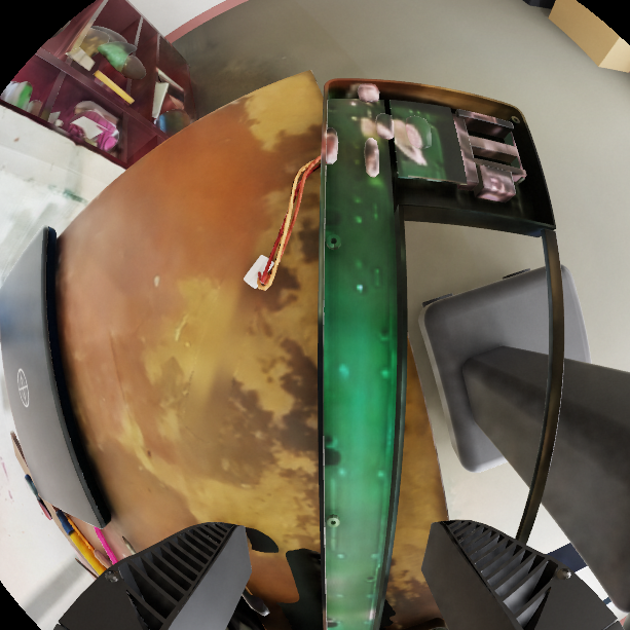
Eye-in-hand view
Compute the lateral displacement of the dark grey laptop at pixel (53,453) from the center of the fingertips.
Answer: Left: 324 mm
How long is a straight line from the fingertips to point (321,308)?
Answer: 88 mm
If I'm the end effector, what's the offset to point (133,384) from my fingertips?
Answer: Left: 160 mm; up: 33 mm; forward: 101 mm
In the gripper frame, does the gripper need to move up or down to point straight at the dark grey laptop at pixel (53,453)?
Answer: Down
